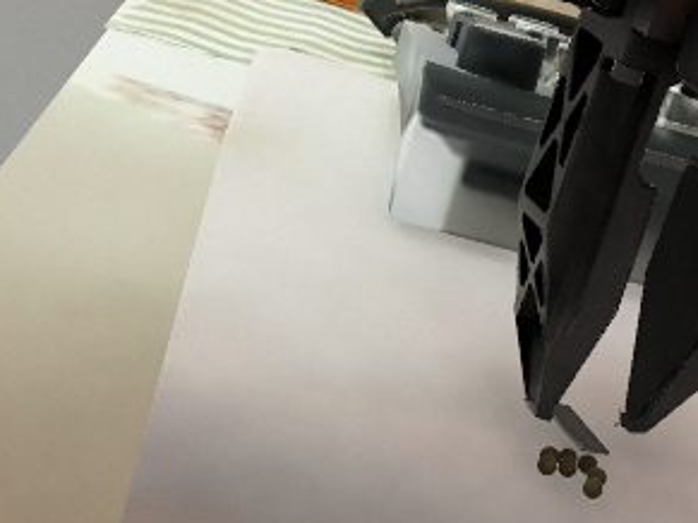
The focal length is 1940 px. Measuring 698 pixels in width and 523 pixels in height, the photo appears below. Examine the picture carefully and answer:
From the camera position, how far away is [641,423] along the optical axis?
1.232 ft

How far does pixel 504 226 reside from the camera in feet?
1.580

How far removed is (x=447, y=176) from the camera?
0.478 m

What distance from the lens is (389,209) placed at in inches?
18.95

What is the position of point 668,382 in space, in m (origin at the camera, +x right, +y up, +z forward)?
(0.061, -0.023, 0.369)

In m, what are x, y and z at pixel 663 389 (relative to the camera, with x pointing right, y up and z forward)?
(0.060, -0.024, 0.370)

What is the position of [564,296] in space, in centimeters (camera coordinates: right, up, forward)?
(3.9, -0.6, 35.3)

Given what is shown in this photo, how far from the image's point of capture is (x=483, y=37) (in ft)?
1.579

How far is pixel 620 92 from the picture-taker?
34.1cm

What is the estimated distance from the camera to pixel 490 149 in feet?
1.561

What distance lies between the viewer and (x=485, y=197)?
0.479m

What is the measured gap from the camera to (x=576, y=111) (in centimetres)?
34.7
